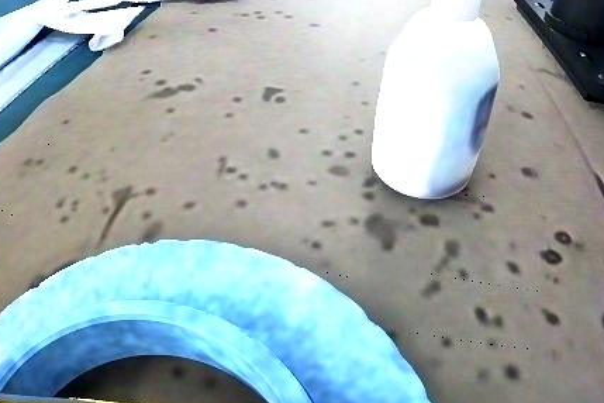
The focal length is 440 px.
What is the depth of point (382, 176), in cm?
17.4
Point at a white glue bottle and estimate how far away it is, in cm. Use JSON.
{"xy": [459, 97], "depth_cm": 14.1}
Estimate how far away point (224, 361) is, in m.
0.091
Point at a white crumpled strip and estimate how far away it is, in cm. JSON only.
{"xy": [69, 13], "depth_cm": 28.2}
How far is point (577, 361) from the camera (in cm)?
11.5
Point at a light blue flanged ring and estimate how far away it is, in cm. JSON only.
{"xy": [185, 314], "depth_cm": 8.7}
